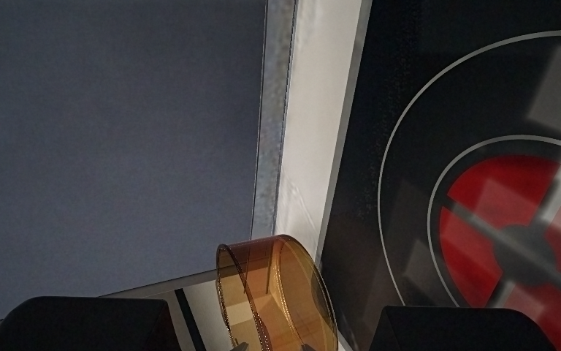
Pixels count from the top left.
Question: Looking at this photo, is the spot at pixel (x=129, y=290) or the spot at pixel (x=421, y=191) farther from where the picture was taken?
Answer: the spot at pixel (x=129, y=290)

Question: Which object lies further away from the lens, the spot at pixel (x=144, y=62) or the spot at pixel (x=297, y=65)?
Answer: the spot at pixel (x=144, y=62)

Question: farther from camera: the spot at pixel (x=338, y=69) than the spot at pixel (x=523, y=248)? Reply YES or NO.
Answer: YES

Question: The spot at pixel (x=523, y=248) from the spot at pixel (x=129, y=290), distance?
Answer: 41.0 cm

